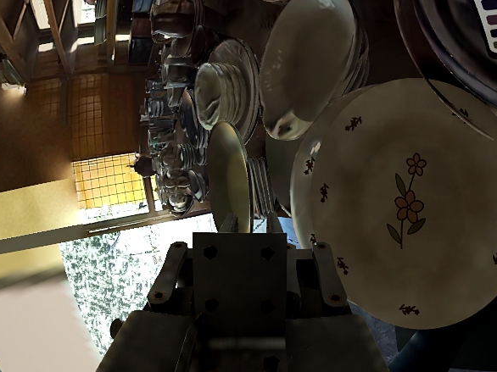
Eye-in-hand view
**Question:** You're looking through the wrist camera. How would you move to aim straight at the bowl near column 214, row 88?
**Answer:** 7.4 centimetres to the left and 13.8 centimetres up should do it.

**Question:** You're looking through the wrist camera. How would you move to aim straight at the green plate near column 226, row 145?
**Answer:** 3.4 centimetres to the left and 5.3 centimetres up should do it.

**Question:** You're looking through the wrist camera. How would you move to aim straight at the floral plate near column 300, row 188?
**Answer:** 4.8 centimetres to the right and 1.5 centimetres up should do it.

